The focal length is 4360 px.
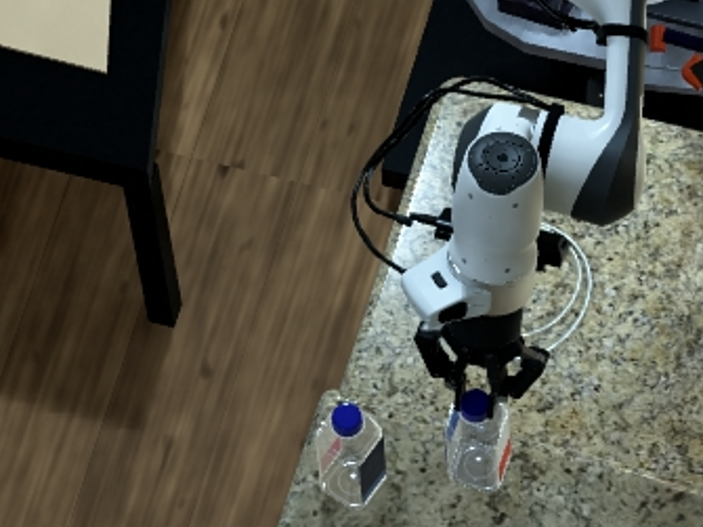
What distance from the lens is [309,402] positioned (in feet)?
18.754

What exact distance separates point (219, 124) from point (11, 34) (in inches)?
20.97

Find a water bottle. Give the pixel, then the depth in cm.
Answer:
[349, 479], 455.3 cm

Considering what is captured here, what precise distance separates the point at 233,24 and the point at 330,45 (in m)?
0.137

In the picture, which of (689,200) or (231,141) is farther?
(231,141)

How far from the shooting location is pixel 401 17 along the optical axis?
5.962 m

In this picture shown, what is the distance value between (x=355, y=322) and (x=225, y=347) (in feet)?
0.575

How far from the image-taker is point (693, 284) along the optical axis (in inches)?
191.42

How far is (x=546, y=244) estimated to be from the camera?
171.66 inches

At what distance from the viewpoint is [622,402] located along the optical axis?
4.803 metres

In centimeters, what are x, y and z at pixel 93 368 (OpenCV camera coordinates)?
(-34.1, 13.9, 575.0)

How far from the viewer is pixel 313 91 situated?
19.415 ft

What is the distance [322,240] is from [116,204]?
283 millimetres

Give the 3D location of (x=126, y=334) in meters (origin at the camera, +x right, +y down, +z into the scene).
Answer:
(-0.297, 0.095, 5.769)

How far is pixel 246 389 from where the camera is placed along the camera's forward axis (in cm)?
572.8

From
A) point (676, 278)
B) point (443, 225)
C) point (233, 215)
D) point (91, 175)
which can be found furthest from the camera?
point (233, 215)

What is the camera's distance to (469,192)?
13.771 feet

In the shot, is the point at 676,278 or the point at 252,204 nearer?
the point at 676,278
